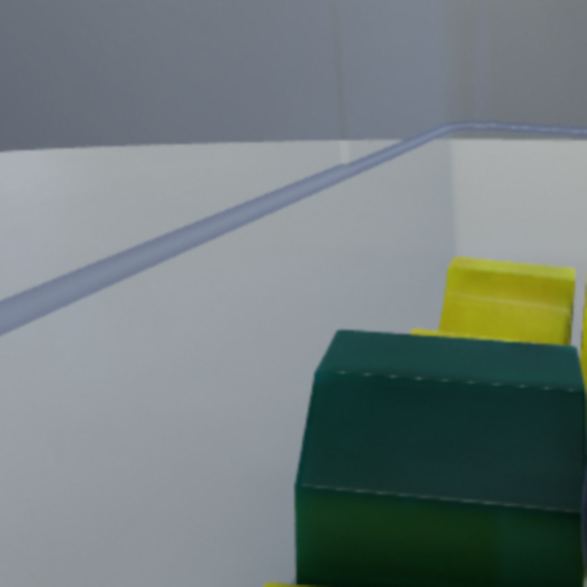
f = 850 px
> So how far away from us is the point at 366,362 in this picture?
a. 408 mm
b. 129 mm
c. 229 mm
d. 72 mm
b. 129 mm
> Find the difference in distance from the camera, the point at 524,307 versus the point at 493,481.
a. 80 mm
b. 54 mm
a. 80 mm
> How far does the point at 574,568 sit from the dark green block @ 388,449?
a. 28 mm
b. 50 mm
a. 28 mm
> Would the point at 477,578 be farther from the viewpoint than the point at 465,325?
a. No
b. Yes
a. No
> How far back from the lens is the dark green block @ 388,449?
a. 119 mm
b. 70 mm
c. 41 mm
a. 119 mm
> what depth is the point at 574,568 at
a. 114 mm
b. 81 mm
a. 114 mm
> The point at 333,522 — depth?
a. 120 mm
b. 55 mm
a. 120 mm
